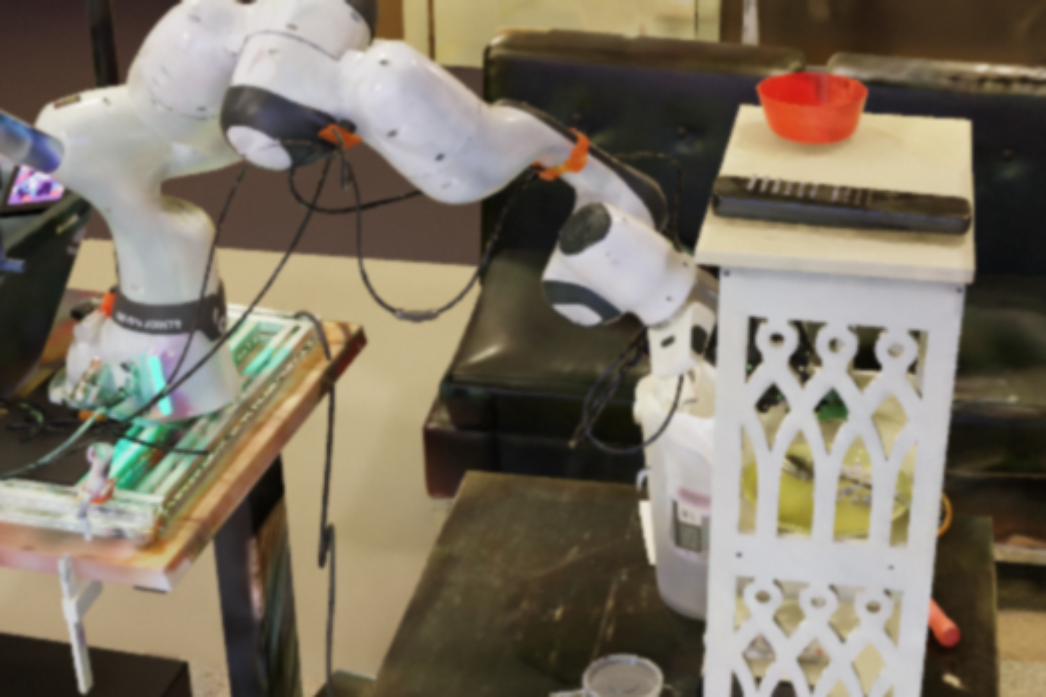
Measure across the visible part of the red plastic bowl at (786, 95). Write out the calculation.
Actual span: about 10.8 cm
Opposite edges: (763, 108), (863, 108)
Apparent span = 863 - 763 = 100 px
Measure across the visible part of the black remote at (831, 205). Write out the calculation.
Actual span: about 25.3 cm
Opposite edges: (711, 193), (971, 219)
Apparent span = sqrt((971 - 711)^2 + (219 - 193)^2) = 261 px
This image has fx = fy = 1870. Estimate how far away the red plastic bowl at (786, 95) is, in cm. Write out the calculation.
Depth = focal length * actual span / apparent span = 1870 * 10.8 / 100 = 202.0 cm
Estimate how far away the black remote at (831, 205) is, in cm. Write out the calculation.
Depth = focal length * actual span / apparent span = 1870 * 25.3 / 261 = 181.3 cm
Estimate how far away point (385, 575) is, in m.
3.27
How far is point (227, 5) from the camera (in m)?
1.85
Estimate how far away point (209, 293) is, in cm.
217.5
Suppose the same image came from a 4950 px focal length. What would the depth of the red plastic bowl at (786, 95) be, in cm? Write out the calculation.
Depth = focal length * actual span / apparent span = 4950 * 10.8 / 100 = 534.6 cm
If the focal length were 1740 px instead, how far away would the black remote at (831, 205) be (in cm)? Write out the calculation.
Depth = focal length * actual span / apparent span = 1740 * 25.3 / 261 = 168.7 cm
